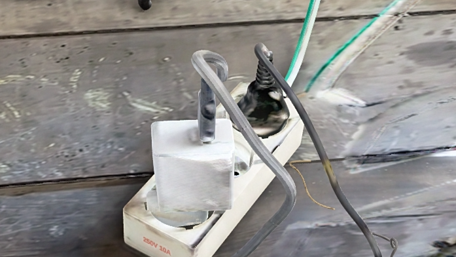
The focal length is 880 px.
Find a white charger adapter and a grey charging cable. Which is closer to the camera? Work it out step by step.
White charger adapter: pixel (199, 182), depth: about 46.7 cm
Grey charging cable: pixel (227, 101), depth: about 39.7 cm
Depths: 39.7 < 46.7
Answer: grey charging cable
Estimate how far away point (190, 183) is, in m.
0.47
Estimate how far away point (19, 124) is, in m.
0.57
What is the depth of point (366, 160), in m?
0.57
